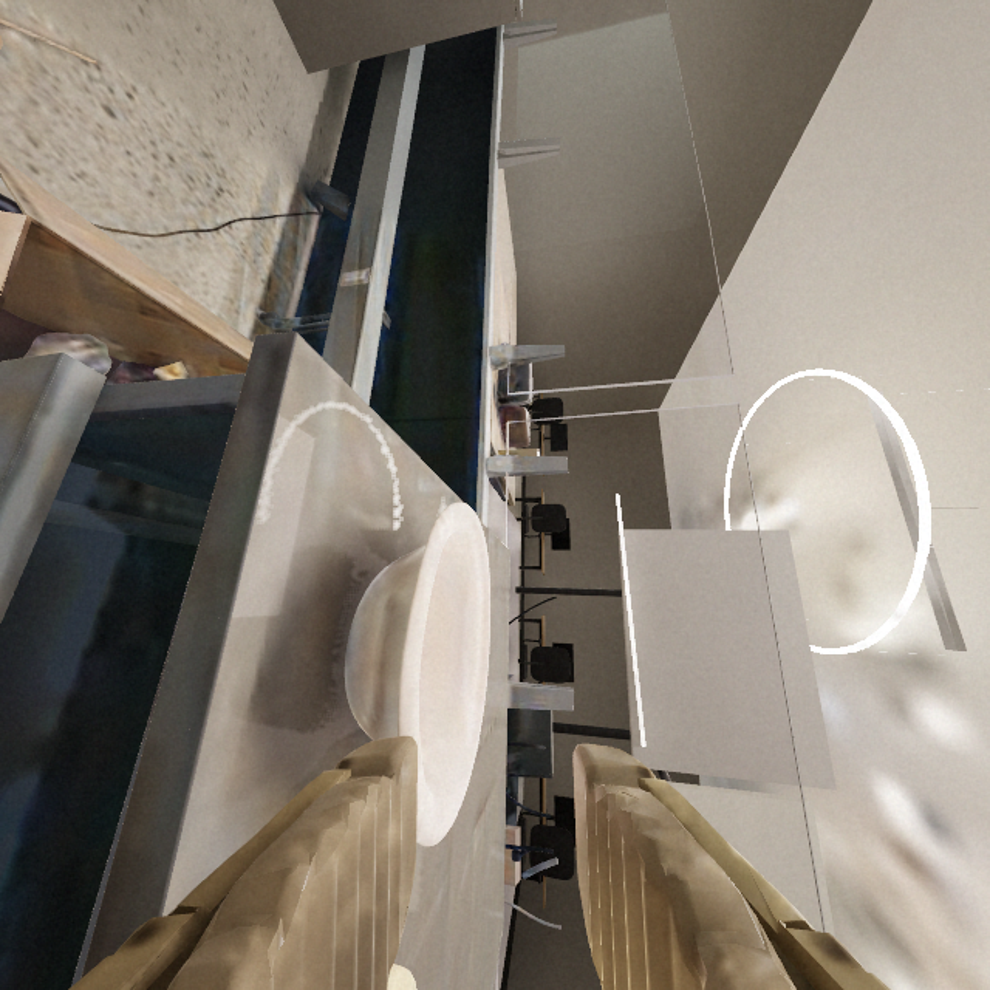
Robot self-check: advance 20 cm in gripper direction; still short of the white bowl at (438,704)?
No.

Figure out if the end effector must move up or down in its own image frame to point at the spot at (5,518).
up

Fingertips: closer than 55 cm to the spot at (5,726)?
Yes.

How far past the fingertips, in the pointing direction, is the spot at (5,518), in cm?
5.5

In the end effector's frame, where vertically is the spot at (40,823) compared with the gripper's line of pointing, in cm? Count down as positive.
+12.7

